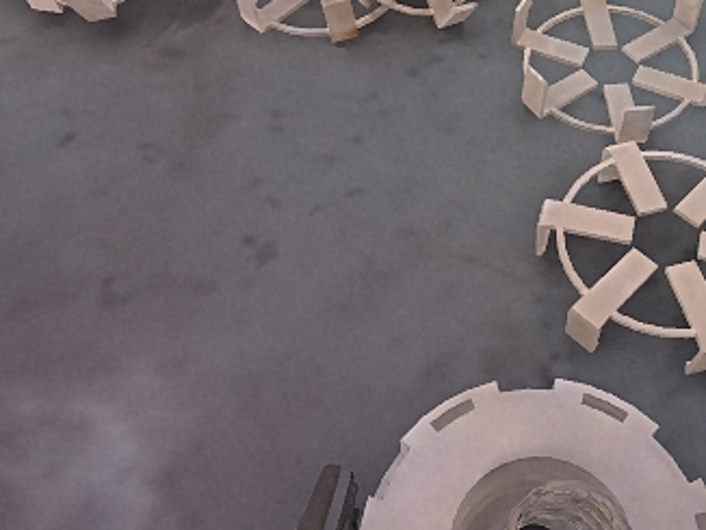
Q: At what distance from the camera does the cream star insert near (x=555, y=213) appear (metres)?
A: ~0.18 meters.
Q: At what distance from the camera does the spot at (x=59, y=524) appear (metres)?
A: ~0.17 meters.
Q: At what distance from the camera does the spot at (x=120, y=466) appear (metres)?
A: ~0.18 meters.
Q: At what distance from the camera does the spot at (x=579, y=217) appear (metres)?
A: ~0.18 meters.
Q: At what distance from the camera does the spot at (x=115, y=420) appear (metres)?
A: ~0.18 meters.
Q: At what distance from the camera does the spot at (x=661, y=451) appear (metres)?
A: ~0.12 meters.
Q: Do you think the spot at (x=267, y=455) or the spot at (x=347, y=500) is closer to the camera?
A: The spot at (x=347, y=500).
